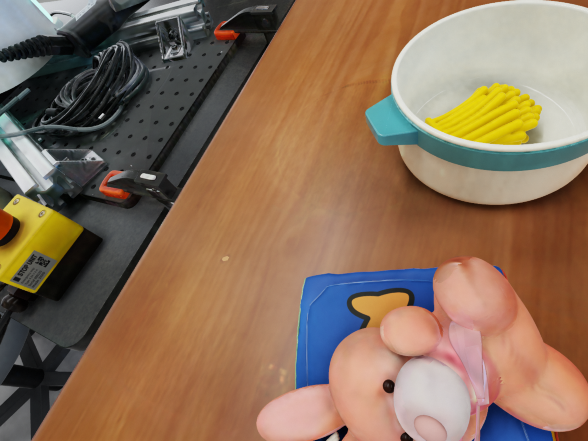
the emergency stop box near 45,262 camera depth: 12.3 inches
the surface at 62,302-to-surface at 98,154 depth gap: 3.5 inches
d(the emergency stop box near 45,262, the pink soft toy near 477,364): 14.0 inches
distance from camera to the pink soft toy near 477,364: 3.1 inches
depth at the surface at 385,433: 3.4 inches
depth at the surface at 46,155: 14.7 inches
